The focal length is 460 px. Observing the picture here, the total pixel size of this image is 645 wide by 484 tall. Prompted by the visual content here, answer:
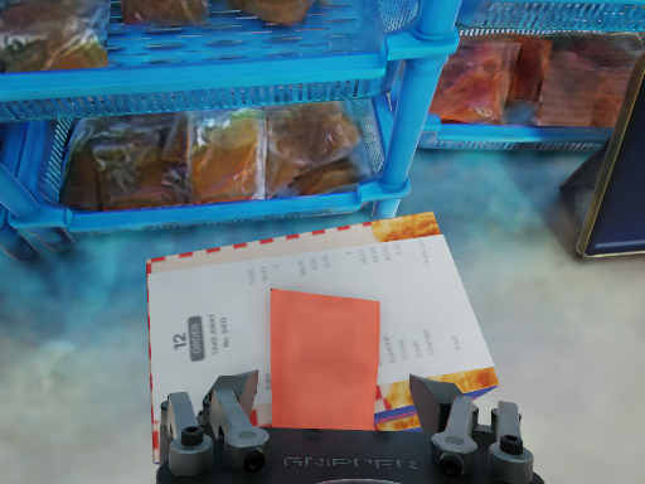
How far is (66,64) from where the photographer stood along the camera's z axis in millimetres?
284

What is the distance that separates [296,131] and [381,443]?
33.5cm

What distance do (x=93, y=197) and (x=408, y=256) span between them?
261 millimetres

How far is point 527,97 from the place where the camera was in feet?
1.529

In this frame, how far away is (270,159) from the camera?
1.356 ft

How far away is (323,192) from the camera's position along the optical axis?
0.403 meters

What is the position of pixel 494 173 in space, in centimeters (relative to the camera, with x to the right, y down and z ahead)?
(16.6, -6.6, 44.5)

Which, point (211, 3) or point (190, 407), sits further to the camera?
point (211, 3)

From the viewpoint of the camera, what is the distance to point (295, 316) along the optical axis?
0.251m

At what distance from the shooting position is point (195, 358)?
24.4cm

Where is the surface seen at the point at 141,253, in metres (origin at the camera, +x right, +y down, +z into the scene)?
(-0.153, 0.010, 0.392)

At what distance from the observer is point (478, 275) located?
392 millimetres

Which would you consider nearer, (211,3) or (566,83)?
(211,3)

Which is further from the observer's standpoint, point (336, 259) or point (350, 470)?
point (336, 259)

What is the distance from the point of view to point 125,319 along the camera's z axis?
0.363 m

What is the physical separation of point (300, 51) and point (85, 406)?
0.965ft

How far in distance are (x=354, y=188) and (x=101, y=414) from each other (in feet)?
0.858
